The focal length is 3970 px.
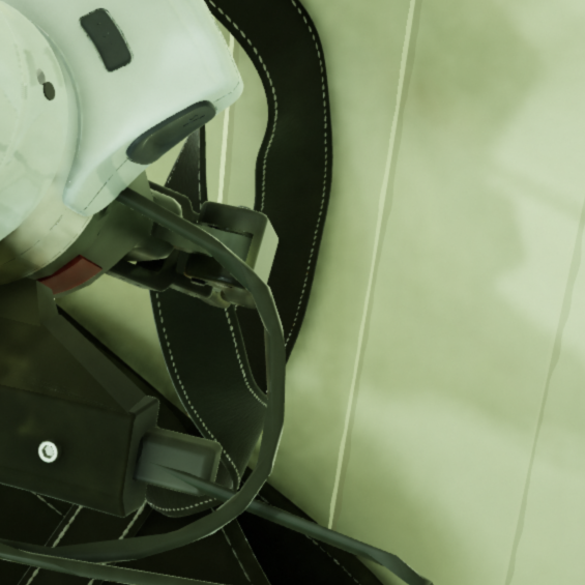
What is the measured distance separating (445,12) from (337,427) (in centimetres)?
29.3

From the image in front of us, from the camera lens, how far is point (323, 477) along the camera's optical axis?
174.3 cm

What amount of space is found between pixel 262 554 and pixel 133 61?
0.590 m

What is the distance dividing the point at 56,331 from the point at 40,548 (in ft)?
0.284

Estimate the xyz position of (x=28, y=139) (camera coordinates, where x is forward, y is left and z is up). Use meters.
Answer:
(1.208, 0.081, 0.047)

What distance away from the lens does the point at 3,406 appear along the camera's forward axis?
1264 mm

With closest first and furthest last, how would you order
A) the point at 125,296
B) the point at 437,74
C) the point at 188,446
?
the point at 188,446, the point at 437,74, the point at 125,296

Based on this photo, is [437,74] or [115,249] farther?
[437,74]

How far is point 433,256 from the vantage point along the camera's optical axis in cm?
157.9

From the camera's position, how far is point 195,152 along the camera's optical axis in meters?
1.487

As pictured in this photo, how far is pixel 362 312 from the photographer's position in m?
1.636

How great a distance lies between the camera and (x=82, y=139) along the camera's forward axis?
1238 mm

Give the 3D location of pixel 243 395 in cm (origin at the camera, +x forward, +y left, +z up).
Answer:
(158.0, 1.9, -4.1)

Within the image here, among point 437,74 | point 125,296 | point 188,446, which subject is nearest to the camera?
point 188,446

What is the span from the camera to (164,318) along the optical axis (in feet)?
5.018

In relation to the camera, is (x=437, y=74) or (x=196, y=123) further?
(x=437, y=74)

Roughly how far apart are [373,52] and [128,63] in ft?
0.909

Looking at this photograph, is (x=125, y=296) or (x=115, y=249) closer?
(x=115, y=249)

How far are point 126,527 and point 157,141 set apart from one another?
0.511 m

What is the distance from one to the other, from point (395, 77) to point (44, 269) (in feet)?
0.867

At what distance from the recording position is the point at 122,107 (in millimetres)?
1241

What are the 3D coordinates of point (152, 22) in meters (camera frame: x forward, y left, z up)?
(1.249, 0.044, 0.085)

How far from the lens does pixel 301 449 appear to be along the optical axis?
1738 millimetres
